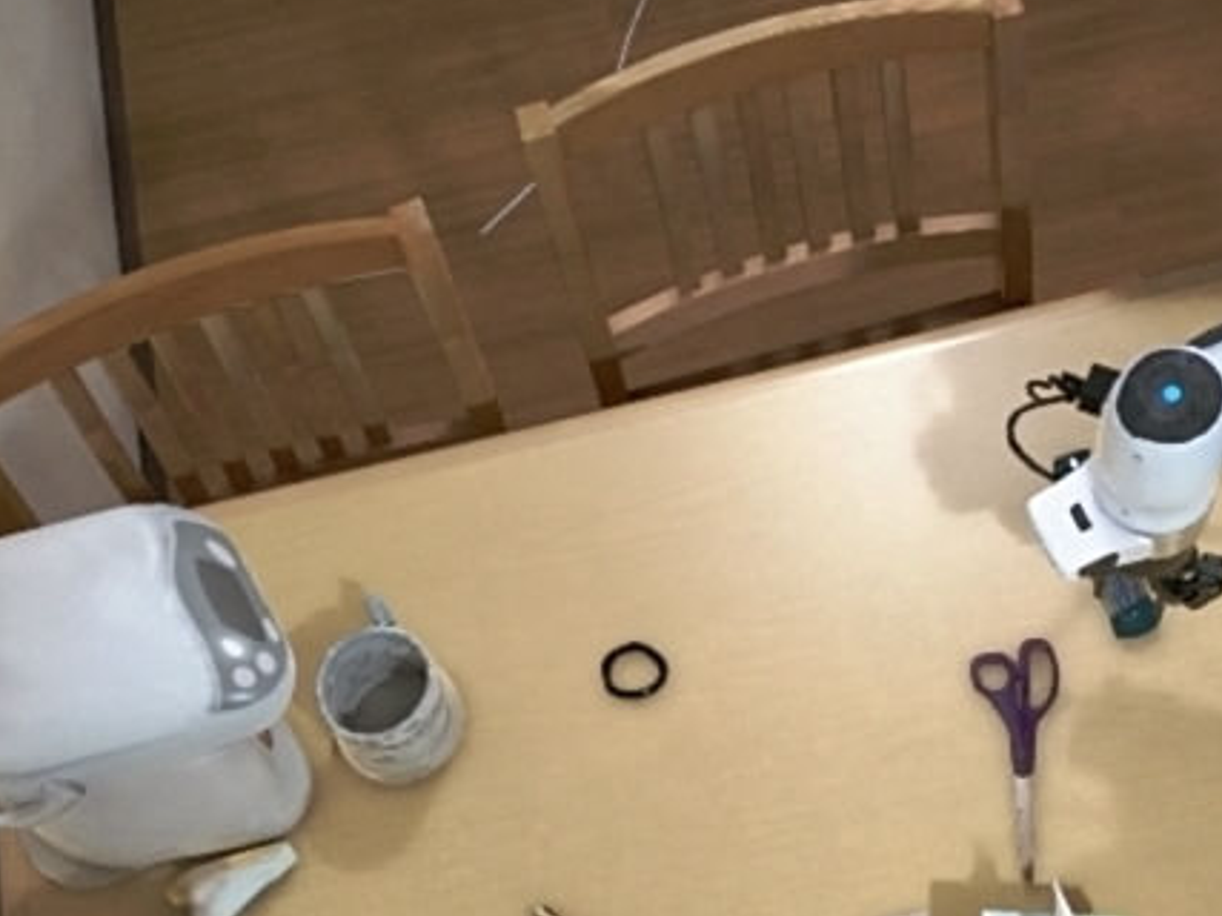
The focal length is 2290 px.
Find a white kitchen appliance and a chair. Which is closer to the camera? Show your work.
White kitchen appliance: pixel (55, 639), depth ~ 166.9 cm
Chair: pixel (542, 133), depth ~ 203.9 cm
Comparison: 166.9 < 203.9
Closer to the camera: white kitchen appliance
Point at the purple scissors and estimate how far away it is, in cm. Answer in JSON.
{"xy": [1008, 702], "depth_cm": 184.8}
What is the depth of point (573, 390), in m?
2.893
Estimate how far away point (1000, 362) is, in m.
2.010
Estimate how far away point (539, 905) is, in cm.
179.8
